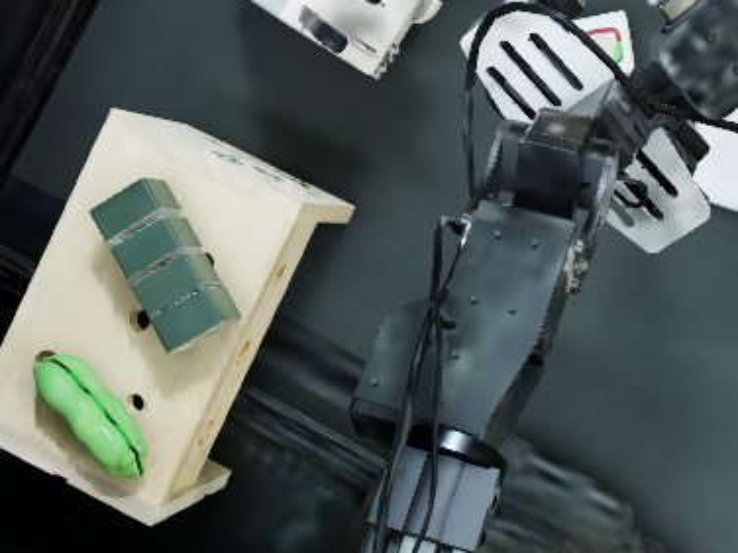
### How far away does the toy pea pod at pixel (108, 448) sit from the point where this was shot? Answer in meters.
0.869 m

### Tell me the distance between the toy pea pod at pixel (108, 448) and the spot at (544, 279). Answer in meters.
0.330 m

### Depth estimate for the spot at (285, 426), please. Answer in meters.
0.996 m

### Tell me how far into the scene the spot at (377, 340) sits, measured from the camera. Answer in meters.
0.634 m

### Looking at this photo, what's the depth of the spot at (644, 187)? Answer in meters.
0.722 m

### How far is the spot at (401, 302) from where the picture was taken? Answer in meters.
0.991 m

